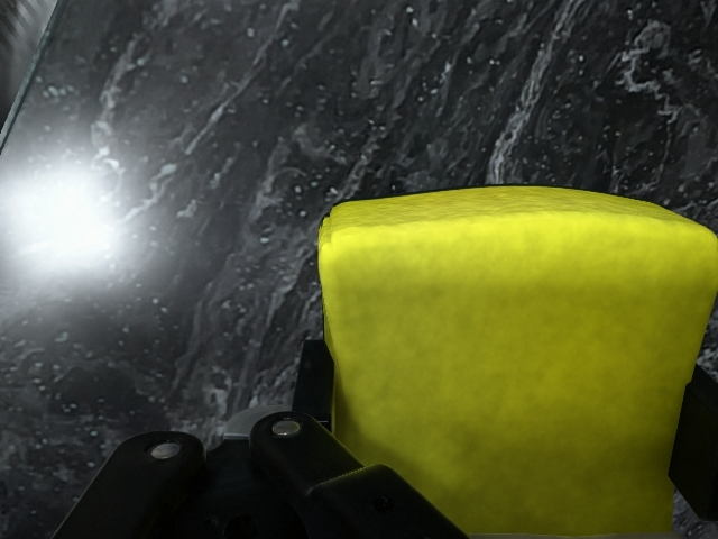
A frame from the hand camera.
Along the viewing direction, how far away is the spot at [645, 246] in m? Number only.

0.128

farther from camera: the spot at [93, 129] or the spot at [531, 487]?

spot at [93, 129]

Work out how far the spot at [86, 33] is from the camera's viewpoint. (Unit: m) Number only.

0.200

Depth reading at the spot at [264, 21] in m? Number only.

0.204

